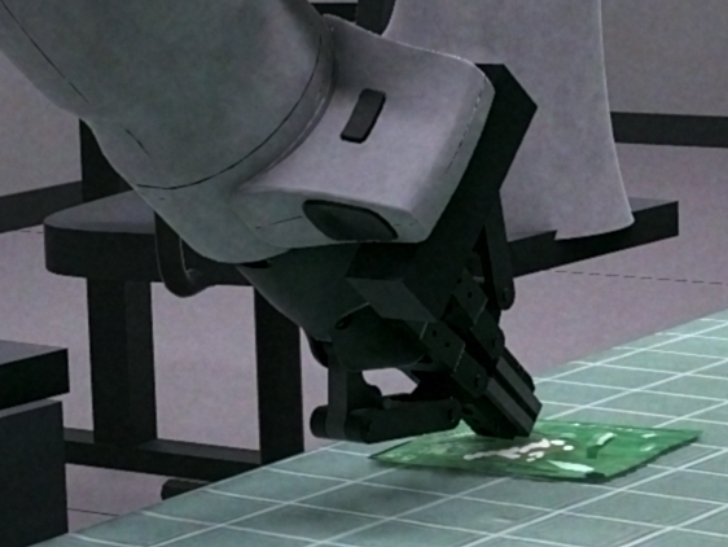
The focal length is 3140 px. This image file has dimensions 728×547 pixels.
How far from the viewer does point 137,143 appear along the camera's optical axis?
104.6 cm

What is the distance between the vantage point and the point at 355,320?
1.129m

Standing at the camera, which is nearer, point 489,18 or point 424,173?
point 424,173

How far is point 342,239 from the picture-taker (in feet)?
3.476

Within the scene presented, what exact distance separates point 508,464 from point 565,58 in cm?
52.5

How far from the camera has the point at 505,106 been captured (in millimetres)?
1080

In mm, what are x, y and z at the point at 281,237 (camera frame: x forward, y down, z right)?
(1068, -12, -28)

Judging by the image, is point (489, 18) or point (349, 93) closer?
point (349, 93)

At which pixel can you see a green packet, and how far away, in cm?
(590, 454), 120.1 cm

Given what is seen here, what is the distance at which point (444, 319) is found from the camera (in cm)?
118.1

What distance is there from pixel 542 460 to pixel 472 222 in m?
0.158

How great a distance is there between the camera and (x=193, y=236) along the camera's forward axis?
1.085 meters

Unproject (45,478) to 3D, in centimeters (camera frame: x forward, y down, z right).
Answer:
(136.7, 8.9, -13.8)

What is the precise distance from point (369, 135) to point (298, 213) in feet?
0.119

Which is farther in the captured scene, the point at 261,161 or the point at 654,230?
the point at 654,230

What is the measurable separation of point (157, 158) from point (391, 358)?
14.3 centimetres

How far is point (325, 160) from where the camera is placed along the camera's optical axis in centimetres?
104.7

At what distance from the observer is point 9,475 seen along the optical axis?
1.350 meters
